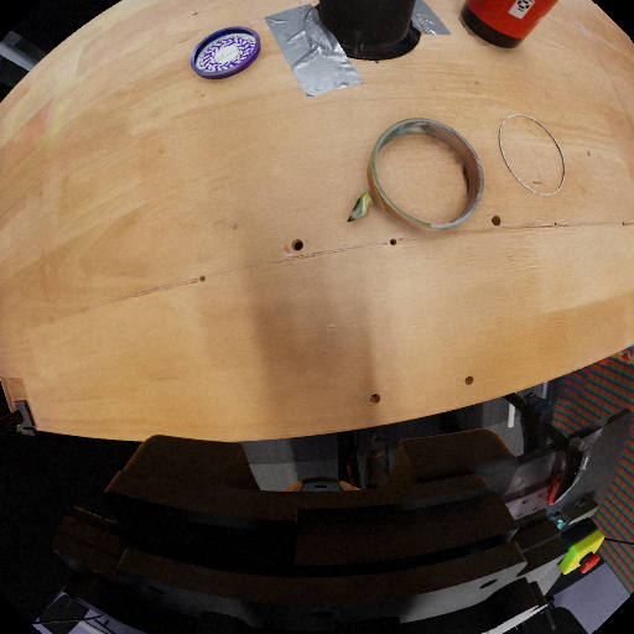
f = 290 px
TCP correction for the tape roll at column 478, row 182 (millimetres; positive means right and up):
(113, 171)
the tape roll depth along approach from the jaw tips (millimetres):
81
